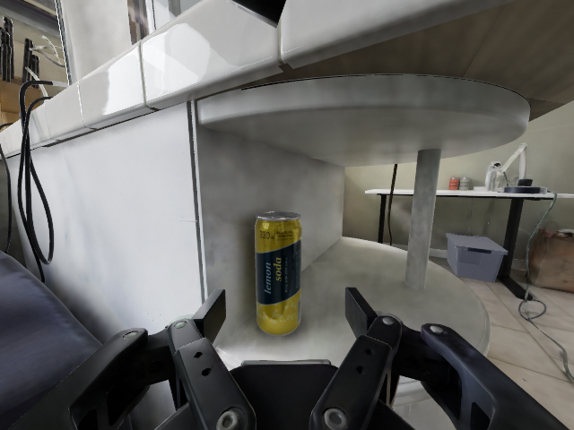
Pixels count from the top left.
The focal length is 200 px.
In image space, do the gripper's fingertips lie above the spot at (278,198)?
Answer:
No.
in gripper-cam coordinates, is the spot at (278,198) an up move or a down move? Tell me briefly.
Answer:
In the picture, up.
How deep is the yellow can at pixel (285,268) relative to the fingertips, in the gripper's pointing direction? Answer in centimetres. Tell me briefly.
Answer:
About 7.2 cm, forward only.
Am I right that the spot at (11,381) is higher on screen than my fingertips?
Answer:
No.
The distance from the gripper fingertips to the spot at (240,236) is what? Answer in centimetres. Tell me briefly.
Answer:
approx 11.8 cm
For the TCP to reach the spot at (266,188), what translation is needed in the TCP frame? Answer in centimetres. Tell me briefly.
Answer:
Roughly 2.8 cm left, 8.9 cm up and 14.5 cm forward.
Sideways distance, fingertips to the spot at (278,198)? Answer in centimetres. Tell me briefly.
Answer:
Maybe 1.2 cm left.
